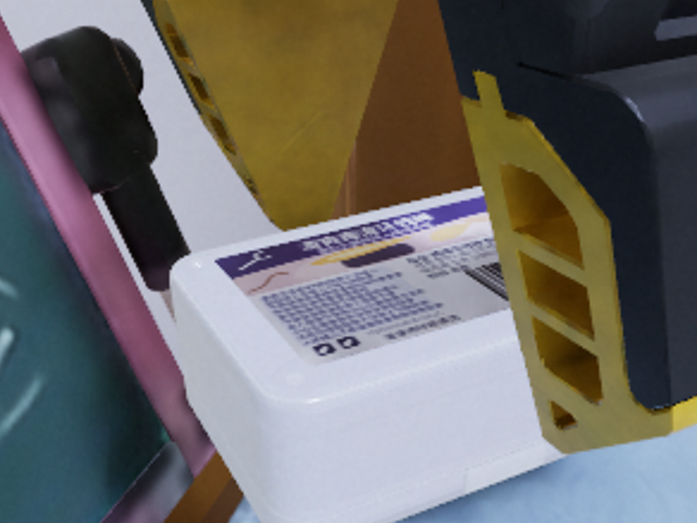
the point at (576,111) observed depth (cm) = 7.0
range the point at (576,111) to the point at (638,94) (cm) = 0.6
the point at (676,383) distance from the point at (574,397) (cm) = 2.1
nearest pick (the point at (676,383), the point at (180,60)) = point at (676,383)
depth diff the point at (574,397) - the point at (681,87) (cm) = 3.5
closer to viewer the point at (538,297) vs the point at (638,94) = point at (638,94)
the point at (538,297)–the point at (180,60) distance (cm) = 11.9
